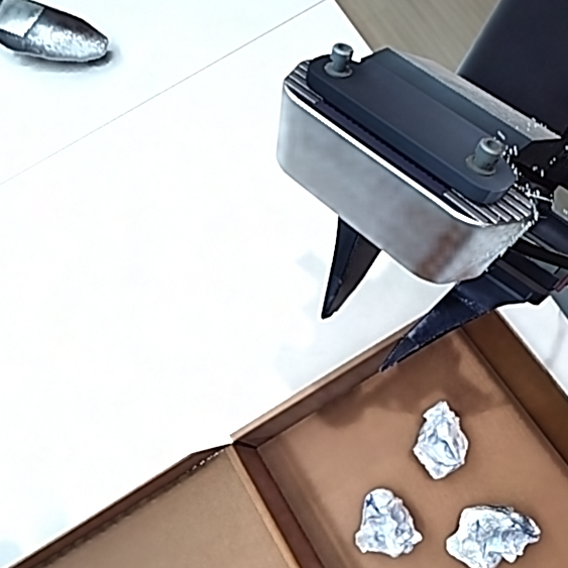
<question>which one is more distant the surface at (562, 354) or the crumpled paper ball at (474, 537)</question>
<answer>the surface at (562, 354)</answer>
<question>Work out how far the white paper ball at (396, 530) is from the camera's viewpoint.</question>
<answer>25.3 cm</answer>
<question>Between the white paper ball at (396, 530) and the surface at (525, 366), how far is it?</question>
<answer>13.3 cm</answer>
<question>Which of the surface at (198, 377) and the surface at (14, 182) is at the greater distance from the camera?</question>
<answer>the surface at (14, 182)</answer>
